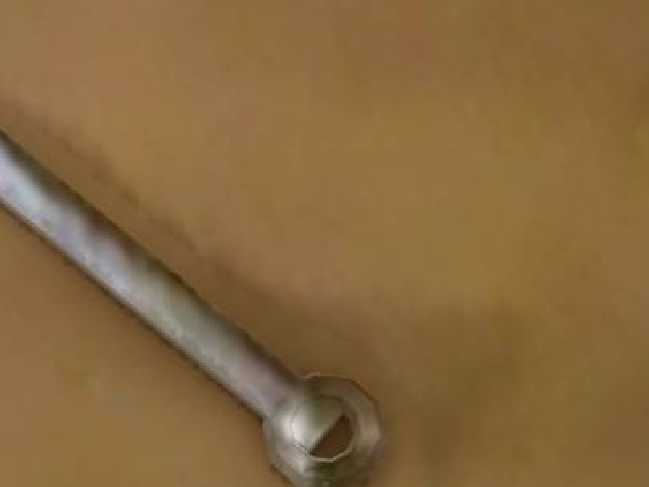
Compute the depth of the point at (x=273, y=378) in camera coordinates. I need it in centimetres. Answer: 44.7
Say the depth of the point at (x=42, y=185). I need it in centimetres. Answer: 45.4
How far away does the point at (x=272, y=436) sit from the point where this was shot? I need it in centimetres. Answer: 44.4
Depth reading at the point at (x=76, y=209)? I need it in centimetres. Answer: 45.3
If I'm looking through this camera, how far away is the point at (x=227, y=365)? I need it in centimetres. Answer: 44.7
